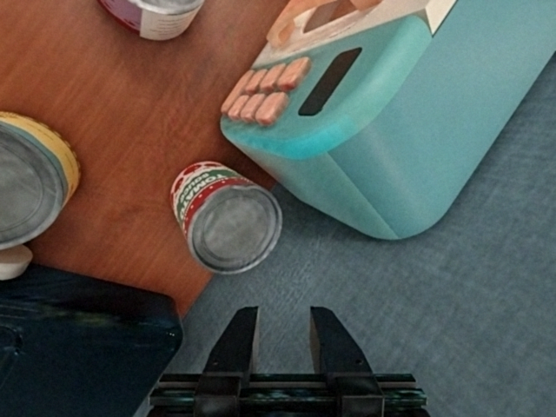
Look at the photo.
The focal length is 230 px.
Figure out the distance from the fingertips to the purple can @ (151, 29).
192mm.
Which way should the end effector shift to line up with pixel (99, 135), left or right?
Left.
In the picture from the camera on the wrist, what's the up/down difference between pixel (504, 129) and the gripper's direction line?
Up 112mm.
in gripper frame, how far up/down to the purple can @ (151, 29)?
Up 172mm.
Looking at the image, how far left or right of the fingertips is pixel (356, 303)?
Right 48mm.
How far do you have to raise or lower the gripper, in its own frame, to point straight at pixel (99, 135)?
Up 112mm.
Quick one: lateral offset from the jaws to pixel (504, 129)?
Right 137mm.
